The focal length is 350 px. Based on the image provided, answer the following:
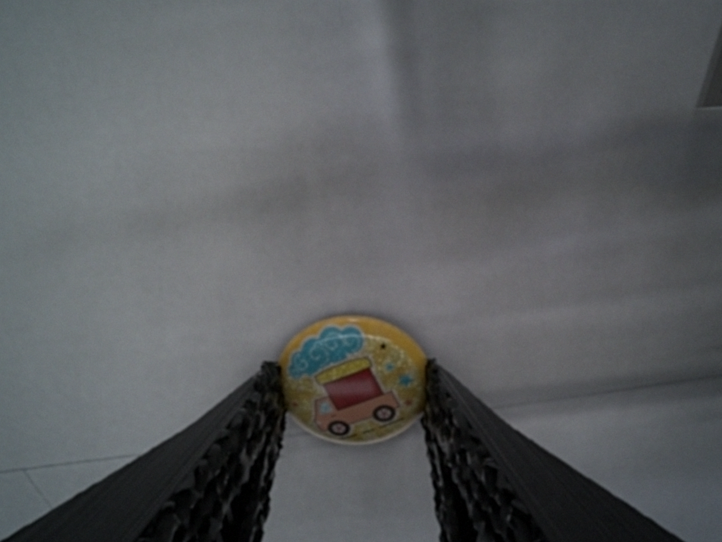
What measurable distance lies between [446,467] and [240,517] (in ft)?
0.150

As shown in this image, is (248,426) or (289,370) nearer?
(248,426)

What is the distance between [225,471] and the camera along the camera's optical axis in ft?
0.189

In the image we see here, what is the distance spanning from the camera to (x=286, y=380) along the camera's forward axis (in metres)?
0.093

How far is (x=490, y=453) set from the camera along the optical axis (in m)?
0.053

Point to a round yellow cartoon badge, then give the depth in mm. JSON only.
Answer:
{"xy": [376, 380], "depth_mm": 90}

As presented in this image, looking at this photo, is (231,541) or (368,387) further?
(368,387)

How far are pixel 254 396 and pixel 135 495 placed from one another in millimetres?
30

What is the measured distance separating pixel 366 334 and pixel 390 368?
1.1 cm

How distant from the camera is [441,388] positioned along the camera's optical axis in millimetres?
78

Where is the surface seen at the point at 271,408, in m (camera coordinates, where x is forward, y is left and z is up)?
(0.084, 0.022, -0.035)

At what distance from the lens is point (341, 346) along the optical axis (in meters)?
0.087

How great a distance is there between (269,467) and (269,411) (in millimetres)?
15

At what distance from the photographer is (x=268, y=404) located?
82 mm

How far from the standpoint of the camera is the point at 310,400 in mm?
93

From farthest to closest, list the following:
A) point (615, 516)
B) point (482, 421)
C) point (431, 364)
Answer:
1. point (431, 364)
2. point (482, 421)
3. point (615, 516)

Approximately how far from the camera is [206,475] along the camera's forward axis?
0.051 meters

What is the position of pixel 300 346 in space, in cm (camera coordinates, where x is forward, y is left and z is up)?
(9.0, 1.6, -2.1)
